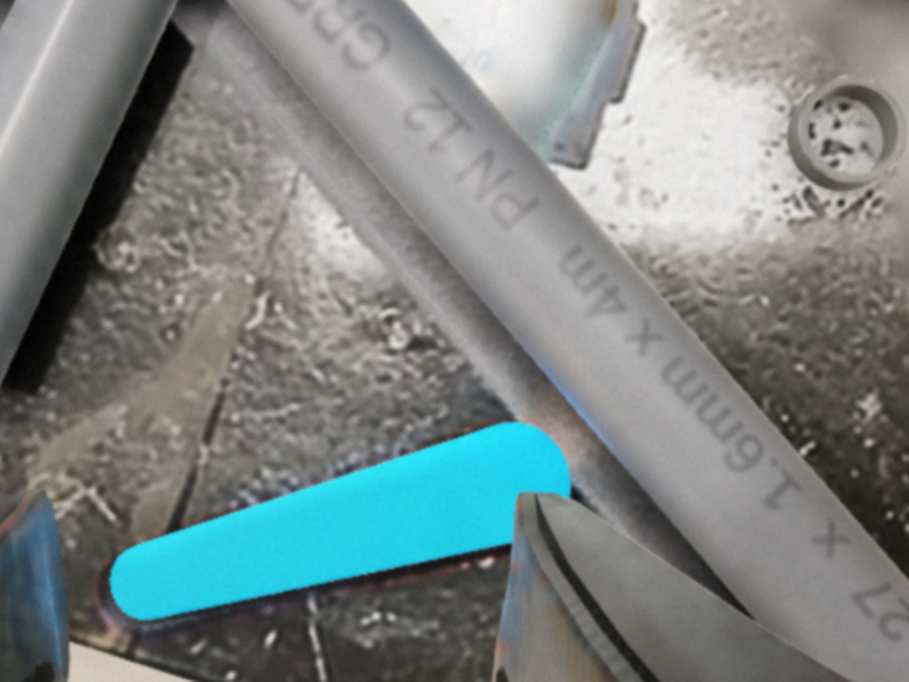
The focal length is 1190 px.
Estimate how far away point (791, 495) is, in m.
0.21
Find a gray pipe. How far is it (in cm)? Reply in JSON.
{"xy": [9, 193], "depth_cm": 21.4}
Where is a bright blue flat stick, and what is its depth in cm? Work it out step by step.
Position in the image: (402, 513)
Edge pixels: (123, 611), (566, 462)
Apparent size = sqrt((566 - 123)**2 + (611 - 462)**2) = 467 px
Physical size ~ 9.0 cm
Depth = focal length * physical size / apparent size = 1190 * 9.0 / 467 = 22.9 cm
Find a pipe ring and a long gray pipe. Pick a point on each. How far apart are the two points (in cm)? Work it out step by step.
Pipe ring: pixel (899, 133), depth ~ 23.7 cm
Long gray pipe: pixel (382, 48), depth ~ 21.7 cm
Difference in the image plane ~ 10.4 cm
Depth difference = 23.7 - 21.7 = 2.0 cm
Total distance = sqrt(difference in the image plane**2 + depth difference**2) = sqrt(10.4**2 + 2.0**2) = 10.6 cm
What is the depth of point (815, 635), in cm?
20.9
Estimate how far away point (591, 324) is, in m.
0.21
